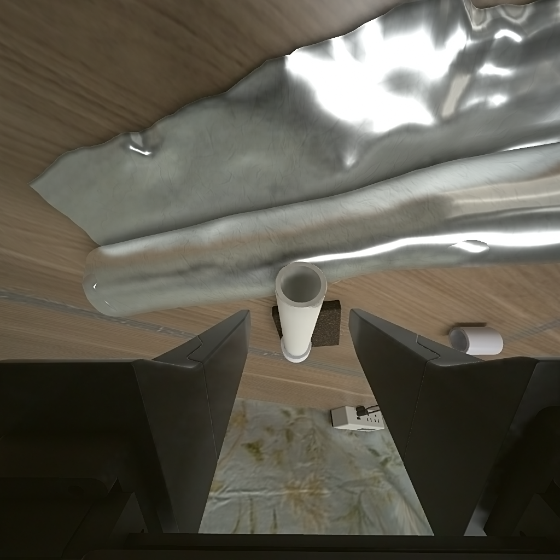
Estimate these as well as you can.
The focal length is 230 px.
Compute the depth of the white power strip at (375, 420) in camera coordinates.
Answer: 63.2 cm
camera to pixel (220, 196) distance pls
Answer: 15.1 cm
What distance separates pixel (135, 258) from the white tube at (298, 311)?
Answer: 11.9 cm
